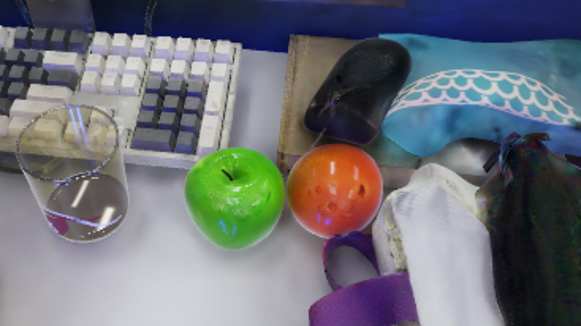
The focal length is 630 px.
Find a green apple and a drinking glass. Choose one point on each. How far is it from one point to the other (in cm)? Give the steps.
Green apple: pixel (250, 203), depth ≈ 46.7 cm
Drinking glass: pixel (91, 200), depth ≈ 47.8 cm
Offset in the image plane ≈ 12.1 cm
Depth offset = 47.8 - 46.7 = 1.1 cm
Total distance = sqrt(offset in the image plane^2 + depth offset^2) = sqrt(12.1^2 + 1.1^2) = 12.1 cm
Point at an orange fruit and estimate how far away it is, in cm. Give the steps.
Position in the image: (350, 189)
Opposite edges: (286, 191), (382, 191)
Apparent size = 382 - 286 = 96 px
True size ≈ 7.2 cm
Depth = focal length * true size / apparent size = 630 * 7.2 / 96 = 47.2 cm
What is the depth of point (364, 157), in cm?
47.7
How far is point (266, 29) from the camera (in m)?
0.646
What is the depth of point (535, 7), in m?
0.571
